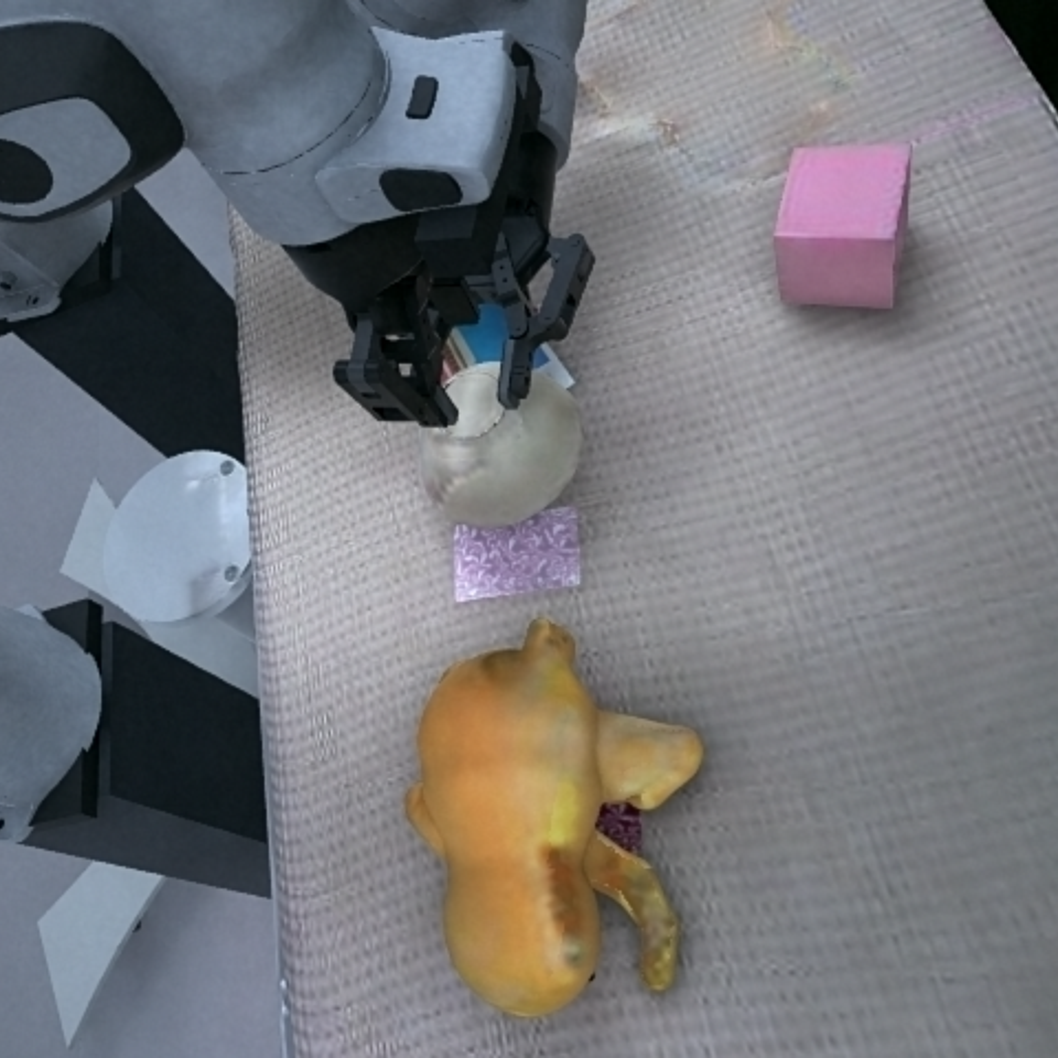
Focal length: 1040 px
Can you estimate how wide the pink cube at 823,206 actually is? (Unit: centimetres) Number only.
7.7
Looking at this photo, is the pink cube at 823,206 or the yellow plush toy at 521,838 farther from where the picture was taken?
pink cube
How far is the pink cube at 823,206 away from the yellow plush toy at 521,838? (Unit: centimetres) Number only.
42.5
